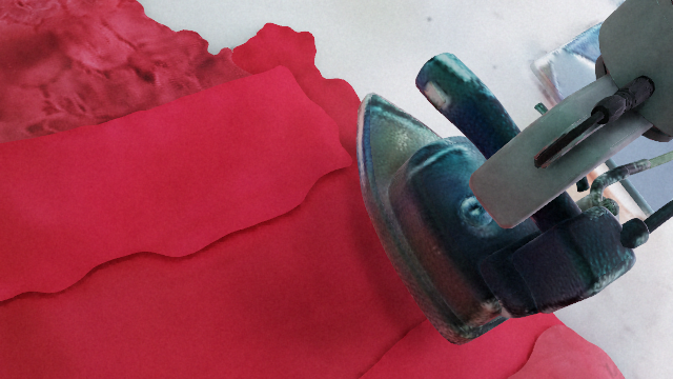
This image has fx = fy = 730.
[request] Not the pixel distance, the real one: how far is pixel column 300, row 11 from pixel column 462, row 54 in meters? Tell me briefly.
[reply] Best guess: 0.185 metres.
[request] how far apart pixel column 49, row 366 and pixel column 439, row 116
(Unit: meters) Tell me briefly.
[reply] About 0.416 metres apart.
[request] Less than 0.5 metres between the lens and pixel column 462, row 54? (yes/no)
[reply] no
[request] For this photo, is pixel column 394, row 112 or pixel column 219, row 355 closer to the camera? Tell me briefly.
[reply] That's pixel column 219, row 355.
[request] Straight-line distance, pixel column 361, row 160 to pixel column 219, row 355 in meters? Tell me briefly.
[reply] Best guess: 0.181 metres.
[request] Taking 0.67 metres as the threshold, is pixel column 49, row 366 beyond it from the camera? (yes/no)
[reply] no
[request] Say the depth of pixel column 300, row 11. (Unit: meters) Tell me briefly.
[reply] 0.681 metres from the camera.
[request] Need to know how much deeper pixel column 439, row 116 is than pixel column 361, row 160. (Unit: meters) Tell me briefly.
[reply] Depth difference is 0.138 metres.
